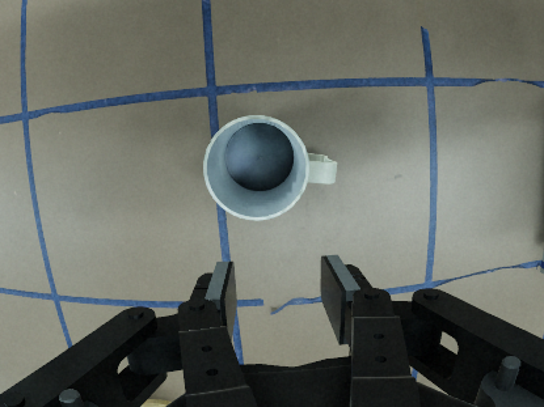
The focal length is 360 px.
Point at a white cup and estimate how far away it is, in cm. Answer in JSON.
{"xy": [269, 168], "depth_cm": 36.7}
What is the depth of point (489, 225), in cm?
37.2
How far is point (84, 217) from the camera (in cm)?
39.3
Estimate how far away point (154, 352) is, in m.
0.095
